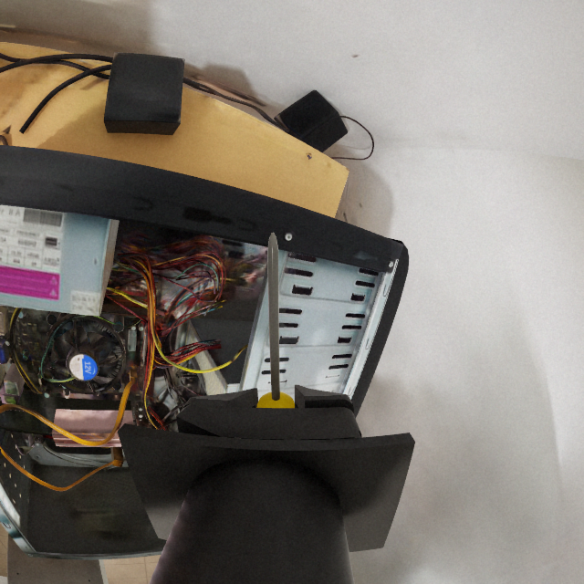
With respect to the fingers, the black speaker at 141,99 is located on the left.
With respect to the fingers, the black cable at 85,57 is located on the left.
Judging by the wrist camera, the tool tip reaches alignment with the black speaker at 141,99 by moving up.
